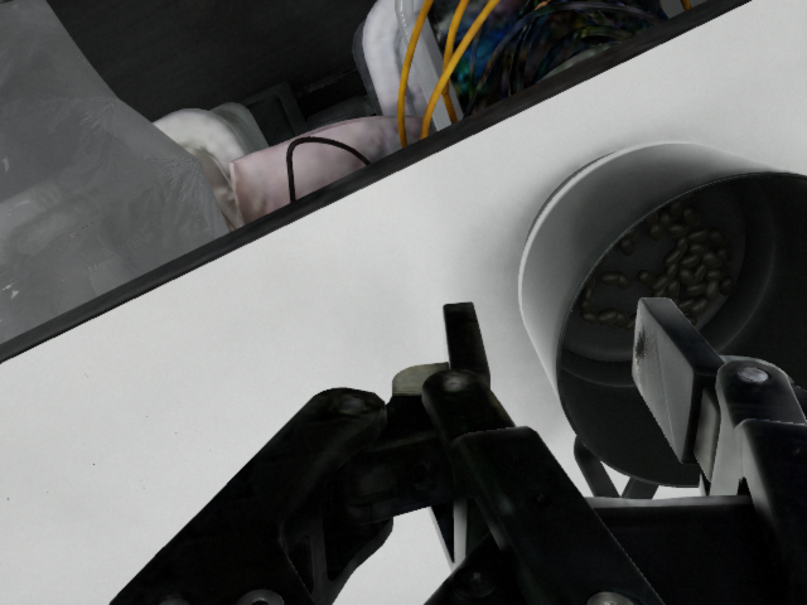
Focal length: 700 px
| the dried beans seen at (715,274) distance along gripper axis (m) | 0.154 |
| pre-approach end effector alignment for pixel (25,586) (m; positive means right and up) | (-0.241, -0.213) |
| fingertip offset to pixel (95,550) (m; positive means right and up and forward) | (-0.202, -0.191, +0.134) |
| side shift to align with the dried beans seen at (715,274) (m; positive means right) | +0.106 |
| pixel (1,537) left or right of hand | left |
| pixel (1,537) vertical displacement from end effector boresight, wrist camera (m; use signs: + is up) | -0.178 |
